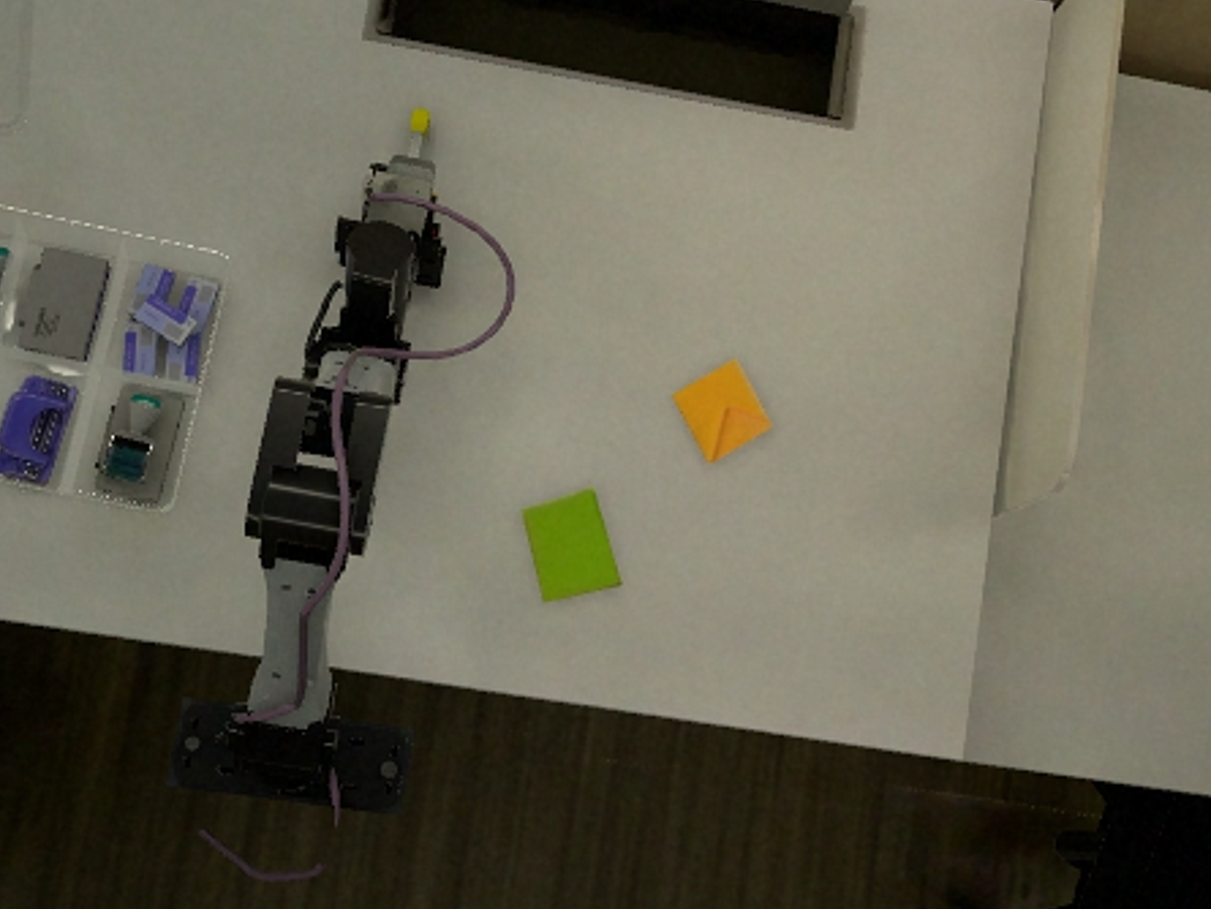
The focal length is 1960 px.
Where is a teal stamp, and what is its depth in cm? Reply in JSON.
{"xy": [126, 466], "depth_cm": 179.3}
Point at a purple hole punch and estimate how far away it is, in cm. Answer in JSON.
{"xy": [31, 423], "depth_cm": 179.0}
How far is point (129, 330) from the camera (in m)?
1.836
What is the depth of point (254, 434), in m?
1.855
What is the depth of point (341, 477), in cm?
148.5
